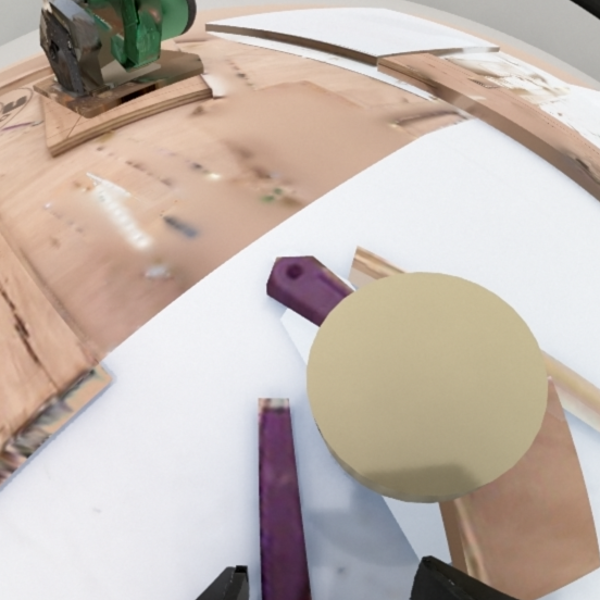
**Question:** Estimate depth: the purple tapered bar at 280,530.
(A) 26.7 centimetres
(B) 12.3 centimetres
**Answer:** B

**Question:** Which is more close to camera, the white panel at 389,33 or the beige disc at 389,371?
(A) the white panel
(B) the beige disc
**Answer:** B

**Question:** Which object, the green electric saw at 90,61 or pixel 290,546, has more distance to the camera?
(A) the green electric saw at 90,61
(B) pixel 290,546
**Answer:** A

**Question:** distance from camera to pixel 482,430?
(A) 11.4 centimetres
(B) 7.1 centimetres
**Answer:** A

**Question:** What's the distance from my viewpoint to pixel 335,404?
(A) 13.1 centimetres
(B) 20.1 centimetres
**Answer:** A

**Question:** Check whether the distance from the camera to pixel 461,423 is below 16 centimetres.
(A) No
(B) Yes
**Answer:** B

